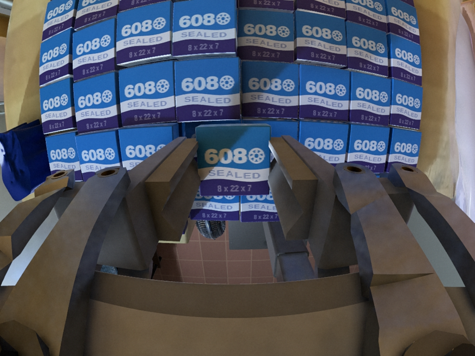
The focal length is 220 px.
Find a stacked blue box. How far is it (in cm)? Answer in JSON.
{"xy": [154, 105], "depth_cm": 11.3}
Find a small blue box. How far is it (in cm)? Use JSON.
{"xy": [141, 37], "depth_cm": 9.9}
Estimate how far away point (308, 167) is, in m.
0.067
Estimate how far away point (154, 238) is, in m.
0.063
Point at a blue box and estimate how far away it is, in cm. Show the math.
Location: (222, 148)
Opposite edges: (197, 160), (270, 159)
Apparent size = √((270 − 197)² + (160 − 159)²) = 73 px
Physical size ≈ 3.6 cm
Depth = focal length × physical size ÷ apparent size = 220 × 3.6 ÷ 73 = 10.8 cm
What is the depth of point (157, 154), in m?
0.080
